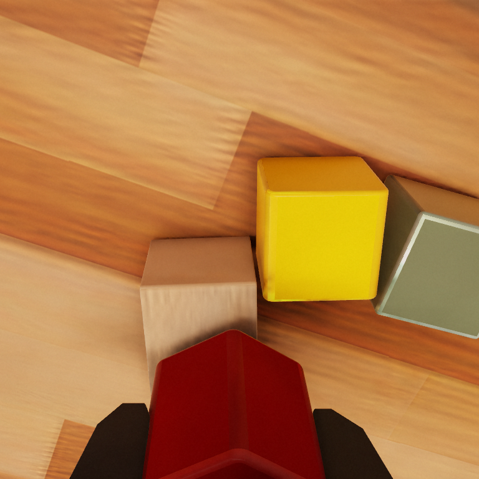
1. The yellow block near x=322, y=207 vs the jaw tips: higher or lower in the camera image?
higher
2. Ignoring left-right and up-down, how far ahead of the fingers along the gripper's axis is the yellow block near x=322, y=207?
about 2.5cm
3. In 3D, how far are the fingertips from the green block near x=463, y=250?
about 7.2cm
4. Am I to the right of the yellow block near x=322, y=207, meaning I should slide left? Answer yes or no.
no
